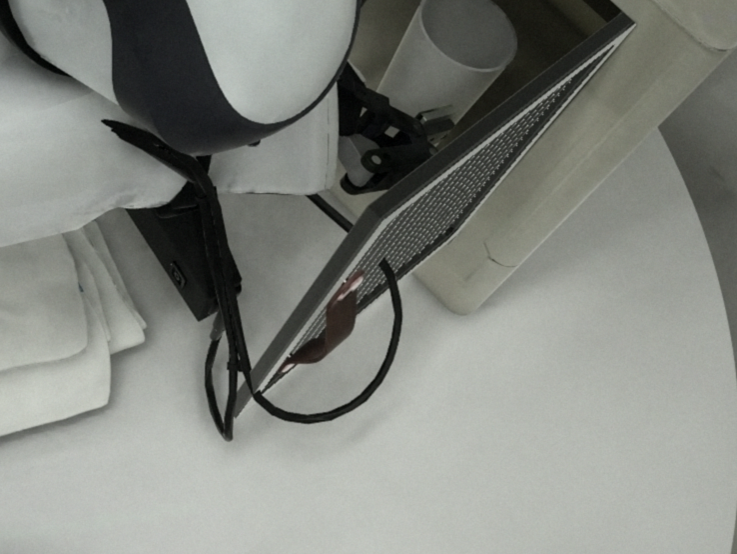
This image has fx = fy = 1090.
Measured from the camera, the spot at pixel x=73, y=28 is 0.348 m away.
From the viewpoint of this photo, the spot at pixel x=637, y=327 is 0.761 m away.
Of the spot at pixel x=430, y=330 and the spot at pixel x=70, y=41, the one in front from the camera's view is the spot at pixel x=70, y=41.
From the viewpoint of this photo, the spot at pixel x=527, y=458 is 0.677 m away.
The spot at pixel x=278, y=219 appears at a camera distance of 0.692 m.
Seen from the camera, the spot at pixel x=630, y=274 lies at a depth of 0.782 m.
Between the spot at pixel x=278, y=219 and the spot at pixel x=430, y=330, the distance is 0.120 m.
